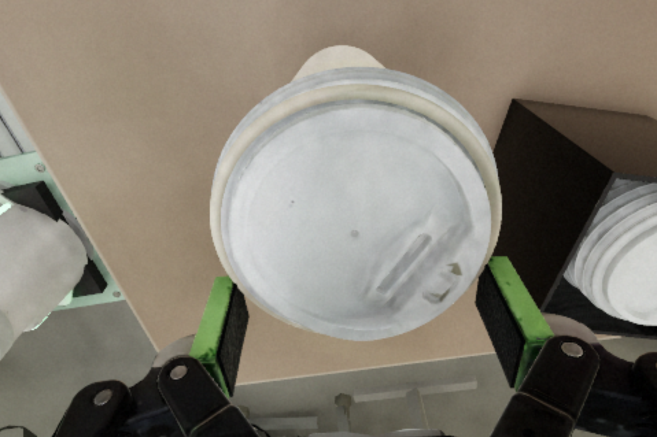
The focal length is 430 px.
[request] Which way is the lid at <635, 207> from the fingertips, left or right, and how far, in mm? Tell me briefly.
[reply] Roughly 168mm to the right for the lid at <635, 207>.
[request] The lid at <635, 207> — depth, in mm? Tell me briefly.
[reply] It's 246mm away.
